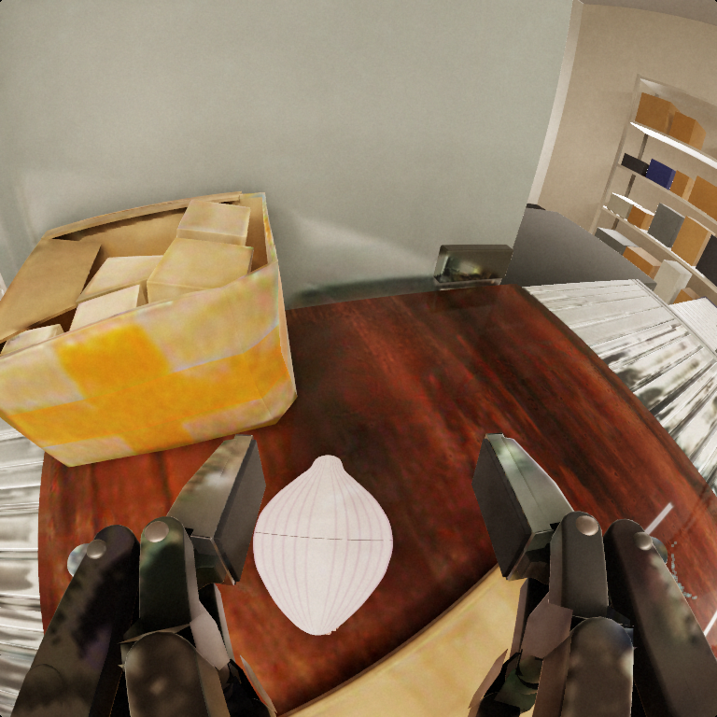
To line the gripper up with the halved purple onion at (310, 504), it should move 1.2 inches left and 3.3 inches down.
The lateral move that lines the hand up with the spot at (119, 338) is 4.7 inches left.
From the wrist cam's viewpoint, getting the tool on the spot at (119, 338) means going up.
The estimated depth of the halved purple onion at (310, 504) from the camera is 7.2 inches.
